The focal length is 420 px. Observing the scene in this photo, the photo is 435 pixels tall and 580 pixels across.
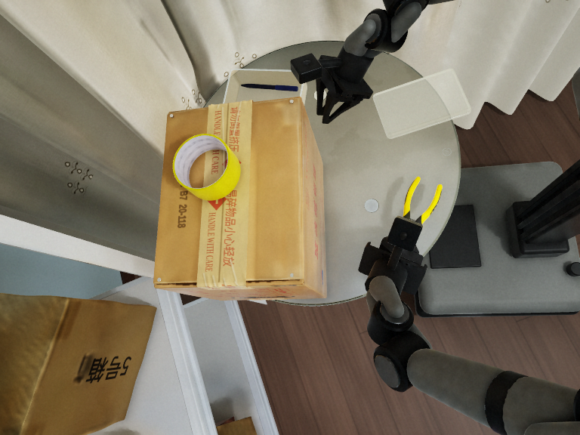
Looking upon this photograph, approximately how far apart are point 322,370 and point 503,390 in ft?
3.685

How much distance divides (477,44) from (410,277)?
0.807 m

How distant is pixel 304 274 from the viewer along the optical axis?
0.564 metres

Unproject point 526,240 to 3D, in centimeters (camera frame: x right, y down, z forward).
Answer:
(67.1, 6.5, 118.1)

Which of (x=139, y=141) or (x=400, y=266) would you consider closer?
(x=400, y=266)

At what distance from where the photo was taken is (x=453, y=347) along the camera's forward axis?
1400 millimetres

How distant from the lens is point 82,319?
1.978 ft

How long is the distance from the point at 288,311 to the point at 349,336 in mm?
239

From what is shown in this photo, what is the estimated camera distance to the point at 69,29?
1.916 feet

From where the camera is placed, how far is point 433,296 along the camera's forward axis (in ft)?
4.196

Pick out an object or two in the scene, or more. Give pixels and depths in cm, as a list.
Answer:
- brown cardboard box (235, 237): 58.2 cm
- translucent plastic box lid (446, 92): 85.0 cm
- yellow tape roll (202, 143): 60.5 cm

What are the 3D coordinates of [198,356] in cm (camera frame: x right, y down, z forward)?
(-25.5, 38.7, 115.2)

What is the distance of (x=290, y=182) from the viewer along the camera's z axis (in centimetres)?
58.8

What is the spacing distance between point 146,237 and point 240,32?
748mm

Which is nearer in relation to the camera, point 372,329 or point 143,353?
point 372,329

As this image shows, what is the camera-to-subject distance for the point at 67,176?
3.232 ft

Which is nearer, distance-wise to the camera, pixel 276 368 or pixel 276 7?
pixel 276 7

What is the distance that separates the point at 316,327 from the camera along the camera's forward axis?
4.942 ft
